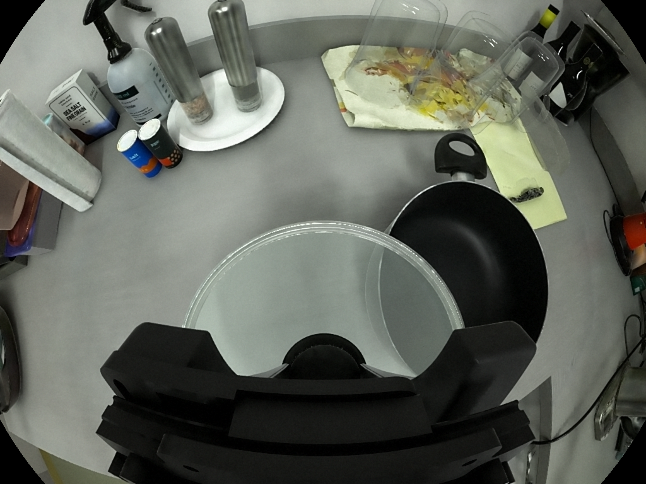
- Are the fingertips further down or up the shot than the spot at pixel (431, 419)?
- In the shot, the fingertips appear further up.
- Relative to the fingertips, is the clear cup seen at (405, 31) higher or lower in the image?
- The clear cup seen at (405, 31) is higher in the image.
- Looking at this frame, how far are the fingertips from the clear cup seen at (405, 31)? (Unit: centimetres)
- Looks like 40.4 centimetres.
